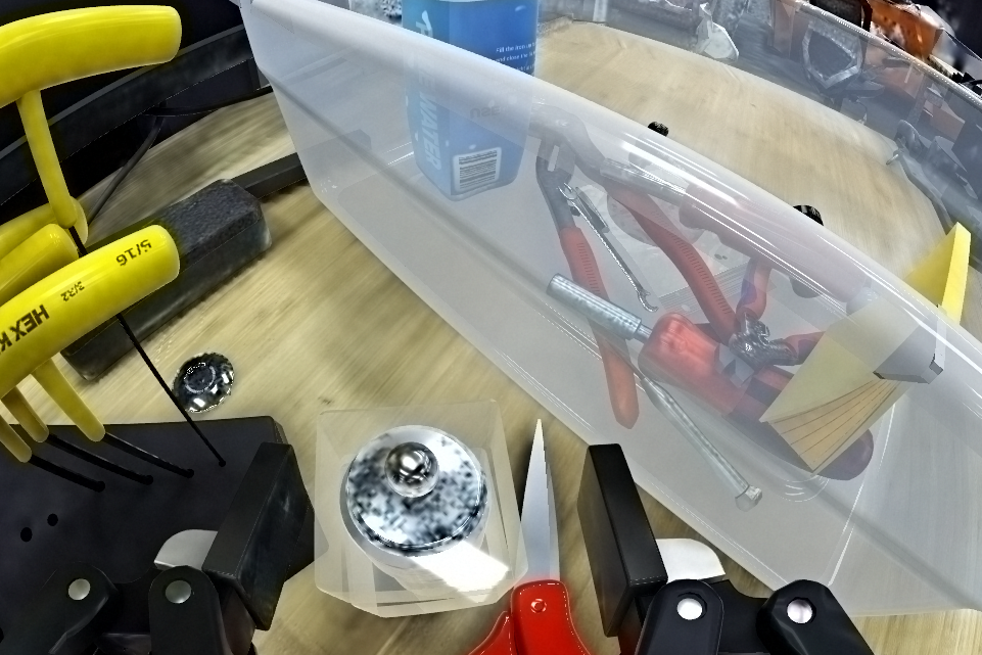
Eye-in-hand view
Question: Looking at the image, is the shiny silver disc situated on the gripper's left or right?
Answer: left

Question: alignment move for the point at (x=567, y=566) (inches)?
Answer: 1.6 inches right / 2.5 inches down

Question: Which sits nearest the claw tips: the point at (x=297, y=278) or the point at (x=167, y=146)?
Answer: the point at (x=297, y=278)

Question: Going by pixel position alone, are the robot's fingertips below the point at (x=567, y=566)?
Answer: no

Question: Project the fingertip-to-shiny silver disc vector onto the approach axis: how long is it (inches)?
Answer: 2.7 inches

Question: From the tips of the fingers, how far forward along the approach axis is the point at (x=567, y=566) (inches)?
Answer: 0.4 inches

